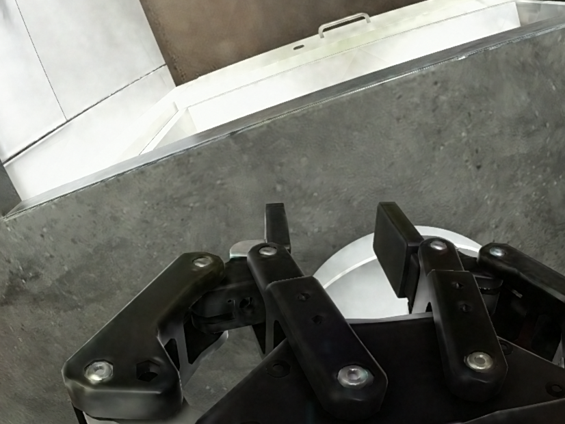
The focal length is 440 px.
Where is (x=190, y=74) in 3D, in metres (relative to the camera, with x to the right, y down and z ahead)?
(-0.240, -0.357, 1.091)

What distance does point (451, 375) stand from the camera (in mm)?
76

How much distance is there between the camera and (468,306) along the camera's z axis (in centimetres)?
9.3

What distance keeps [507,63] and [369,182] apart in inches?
5.02

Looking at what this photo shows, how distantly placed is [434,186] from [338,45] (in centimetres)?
49.3

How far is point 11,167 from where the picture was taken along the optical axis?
0.37 metres

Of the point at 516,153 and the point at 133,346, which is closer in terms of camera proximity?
the point at 133,346

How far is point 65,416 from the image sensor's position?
42.4 centimetres

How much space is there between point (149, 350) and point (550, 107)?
0.31m

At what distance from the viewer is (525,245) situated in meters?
0.32

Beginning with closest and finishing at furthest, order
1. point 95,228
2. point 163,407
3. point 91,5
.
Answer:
point 163,407, point 95,228, point 91,5

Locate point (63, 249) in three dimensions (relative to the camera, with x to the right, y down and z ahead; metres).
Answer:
(-0.174, 0.033, 0.321)

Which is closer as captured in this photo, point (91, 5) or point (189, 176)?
point (189, 176)

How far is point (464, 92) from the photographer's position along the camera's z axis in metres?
0.27

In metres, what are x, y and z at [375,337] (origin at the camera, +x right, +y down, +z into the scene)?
(0.021, 0.028, 0.094)

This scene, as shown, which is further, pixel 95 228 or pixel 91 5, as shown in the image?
pixel 91 5

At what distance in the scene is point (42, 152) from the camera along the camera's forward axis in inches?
16.78

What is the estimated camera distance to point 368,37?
708mm

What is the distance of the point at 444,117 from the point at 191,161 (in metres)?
0.17

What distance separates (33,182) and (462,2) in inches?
29.02

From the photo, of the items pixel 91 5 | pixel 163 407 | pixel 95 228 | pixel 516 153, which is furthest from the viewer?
pixel 91 5

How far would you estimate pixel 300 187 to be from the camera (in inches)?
11.75

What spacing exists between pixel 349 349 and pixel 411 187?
23.6 centimetres
